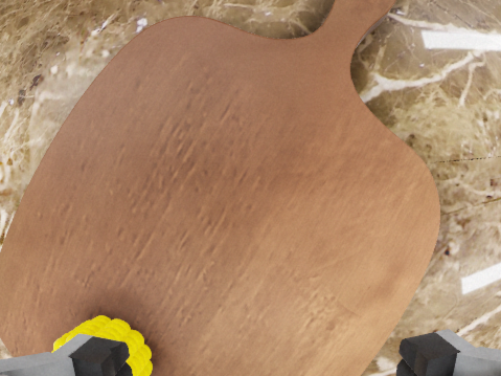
does the tool need to go right to center on the brown cutting board at <303, 203>
Answer: yes
Please estimate how far the brown cutting board at <303, 203> lies ahead of the gripper tips along its pointing axis. In inches, please.
Answer: 2.6 in
